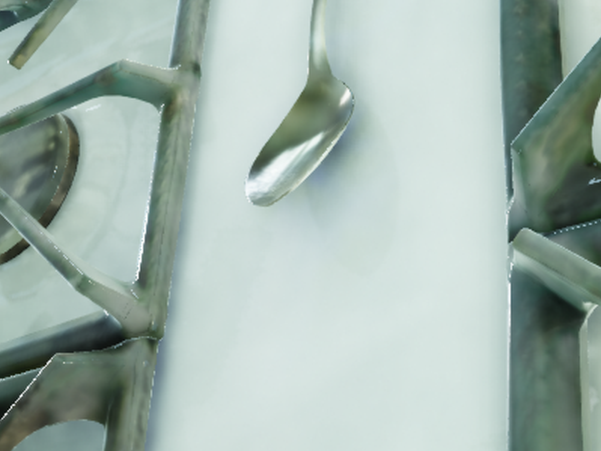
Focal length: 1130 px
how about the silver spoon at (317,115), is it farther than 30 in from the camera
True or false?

false

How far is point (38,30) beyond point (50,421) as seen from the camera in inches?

4.5

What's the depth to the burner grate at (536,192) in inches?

12.4

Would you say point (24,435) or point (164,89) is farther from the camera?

point (164,89)

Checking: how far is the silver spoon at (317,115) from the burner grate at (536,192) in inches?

4.5

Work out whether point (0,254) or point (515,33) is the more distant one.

point (0,254)

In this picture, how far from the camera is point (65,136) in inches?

20.8

